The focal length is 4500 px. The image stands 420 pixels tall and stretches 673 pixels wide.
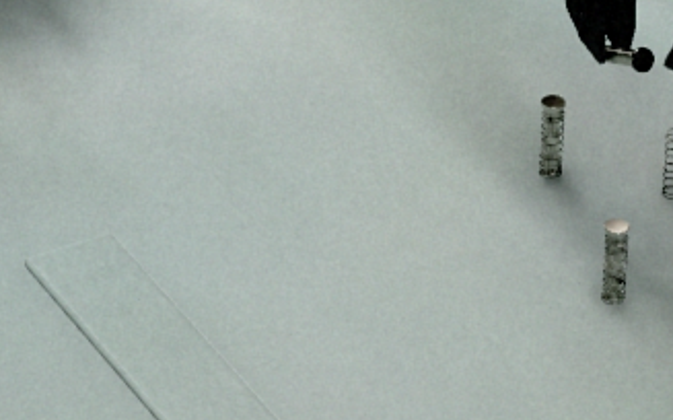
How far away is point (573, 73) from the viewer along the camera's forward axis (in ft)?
10.52

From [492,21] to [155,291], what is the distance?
41.5 centimetres

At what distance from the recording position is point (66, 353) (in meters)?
2.92

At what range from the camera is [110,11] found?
10.713ft

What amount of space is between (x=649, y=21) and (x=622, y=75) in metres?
0.07

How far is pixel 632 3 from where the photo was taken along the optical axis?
2.96 m

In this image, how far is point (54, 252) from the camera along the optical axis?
3.01 m

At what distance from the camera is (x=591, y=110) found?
10.395 feet

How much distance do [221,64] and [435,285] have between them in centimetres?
30.4

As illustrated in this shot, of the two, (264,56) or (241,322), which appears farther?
(264,56)

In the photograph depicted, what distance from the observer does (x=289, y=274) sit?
3.00 metres

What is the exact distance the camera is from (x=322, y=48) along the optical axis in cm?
322.9

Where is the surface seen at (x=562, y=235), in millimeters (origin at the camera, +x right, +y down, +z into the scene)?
(153, 17, 3042)

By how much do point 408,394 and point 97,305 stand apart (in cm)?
22.1

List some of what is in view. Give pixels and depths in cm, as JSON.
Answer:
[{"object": "metal pin", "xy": [554, 110], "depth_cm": 306.3}]

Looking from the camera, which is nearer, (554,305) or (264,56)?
(554,305)

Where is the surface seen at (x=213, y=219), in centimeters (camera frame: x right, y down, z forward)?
(-8.4, 0.6, 305.2)
